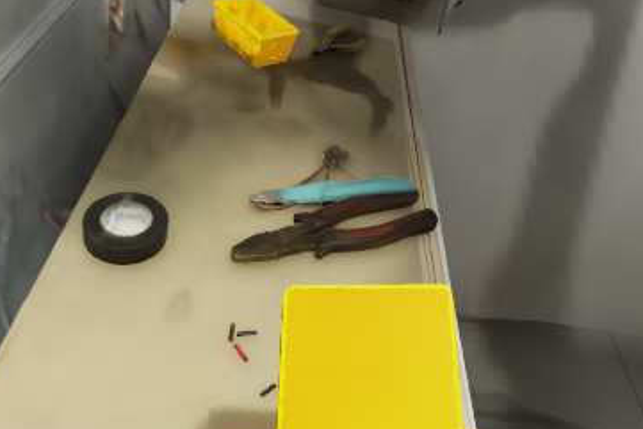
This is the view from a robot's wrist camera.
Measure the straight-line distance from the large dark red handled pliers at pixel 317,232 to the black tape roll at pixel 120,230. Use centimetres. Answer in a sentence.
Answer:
The vector from the large dark red handled pliers at pixel 317,232 to the black tape roll at pixel 120,230 has a length of 17.1 centimetres.
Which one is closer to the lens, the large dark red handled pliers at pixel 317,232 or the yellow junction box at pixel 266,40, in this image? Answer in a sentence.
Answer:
Of the large dark red handled pliers at pixel 317,232 and the yellow junction box at pixel 266,40, the one in front from the camera's view is the large dark red handled pliers.
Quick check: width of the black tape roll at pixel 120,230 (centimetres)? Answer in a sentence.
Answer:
To grasp the black tape roll at pixel 120,230, the gripper must open about 6.5 centimetres.
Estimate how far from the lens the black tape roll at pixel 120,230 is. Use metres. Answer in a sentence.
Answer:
Along the camera's viewing axis, the black tape roll at pixel 120,230 is 0.511 metres out.
